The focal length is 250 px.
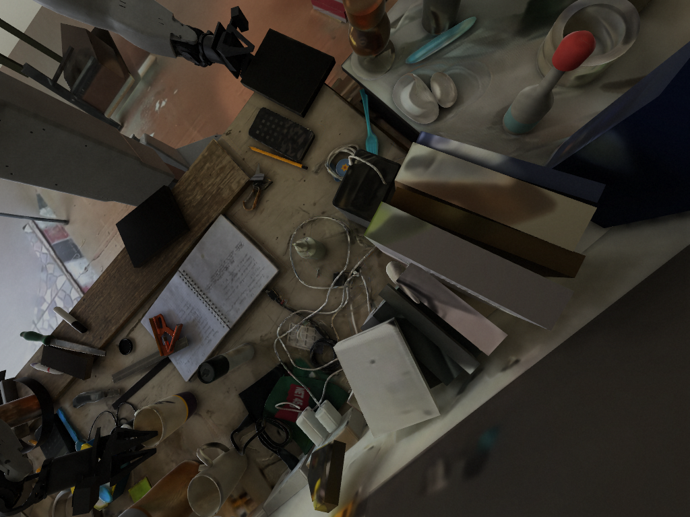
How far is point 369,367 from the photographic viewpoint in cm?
36.3

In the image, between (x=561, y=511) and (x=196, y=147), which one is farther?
(x=196, y=147)

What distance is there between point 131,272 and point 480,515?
87.5 cm

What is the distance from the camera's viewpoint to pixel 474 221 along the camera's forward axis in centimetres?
27.2

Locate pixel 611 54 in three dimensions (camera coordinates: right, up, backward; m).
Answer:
(0.410, 0.313, -0.383)

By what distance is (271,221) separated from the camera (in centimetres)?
61.9

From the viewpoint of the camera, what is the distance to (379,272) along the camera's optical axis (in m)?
0.554

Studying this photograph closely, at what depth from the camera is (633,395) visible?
182 mm

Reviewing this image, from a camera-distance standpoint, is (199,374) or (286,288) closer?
(199,374)

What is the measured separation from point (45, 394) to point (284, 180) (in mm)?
955

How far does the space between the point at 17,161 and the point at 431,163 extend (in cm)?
89.8

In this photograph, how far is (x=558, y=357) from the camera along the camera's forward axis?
267 mm

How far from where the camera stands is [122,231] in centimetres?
68.6

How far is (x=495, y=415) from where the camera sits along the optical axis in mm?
266

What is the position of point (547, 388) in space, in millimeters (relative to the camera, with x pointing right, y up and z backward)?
(199, -127, -244)

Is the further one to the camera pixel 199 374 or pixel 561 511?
pixel 199 374

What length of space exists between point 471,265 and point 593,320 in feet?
0.520

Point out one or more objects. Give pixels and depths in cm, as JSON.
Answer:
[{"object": "blue utensil", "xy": [424, 52], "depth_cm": 48.3}, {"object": "rough wooden plank", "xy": [215, 178], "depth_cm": 64.2}, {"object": "white box", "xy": [361, 355], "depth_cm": 36.7}, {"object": "black rectangular slab", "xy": [288, 67], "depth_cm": 60.9}, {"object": "pink rectangular slab", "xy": [413, 284], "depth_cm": 32.6}]
